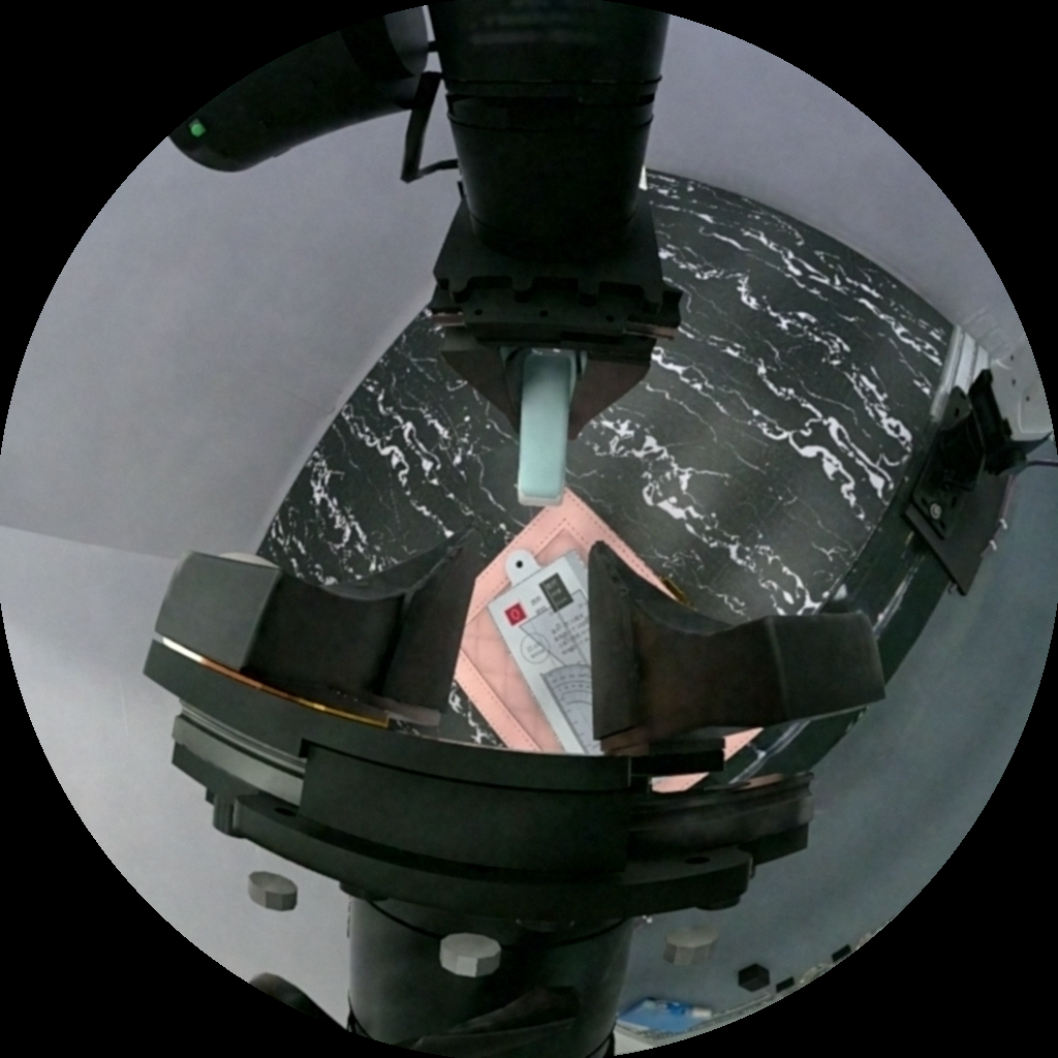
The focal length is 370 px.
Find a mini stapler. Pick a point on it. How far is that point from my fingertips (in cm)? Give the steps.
Where the fingertips would meet: pixel (537, 530), depth ~ 14.1 cm
Mini stapler: pixel (551, 437), depth ~ 15.4 cm
Forward = object depth - fingertip depth = 15.4 - 14.1 = 1.3 cm
Right of the fingertips ~ 0.6 cm
Down from the fingertips ~ -4.0 cm
Distance = sqrt(forward**2 + right**2 + down**2) = sqrt(1.3**2 + 0.6**2 + (-4.0)**2) = 4.2 cm
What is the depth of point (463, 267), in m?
0.096
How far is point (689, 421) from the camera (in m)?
0.348
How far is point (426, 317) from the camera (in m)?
0.529
